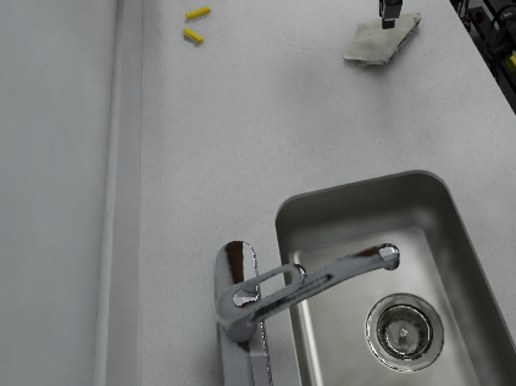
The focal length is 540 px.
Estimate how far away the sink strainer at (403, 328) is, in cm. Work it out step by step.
Actual size ≈ 8.0 cm
Endpoints: (403, 305), (403, 359)
Size in the image = 359 - 305 = 54 px
Distance = focal length · actual size / size in the image = 540 · 8.0 / 54 = 80.0 cm
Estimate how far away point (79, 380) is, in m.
0.563
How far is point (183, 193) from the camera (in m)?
0.854
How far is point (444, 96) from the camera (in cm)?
91.3
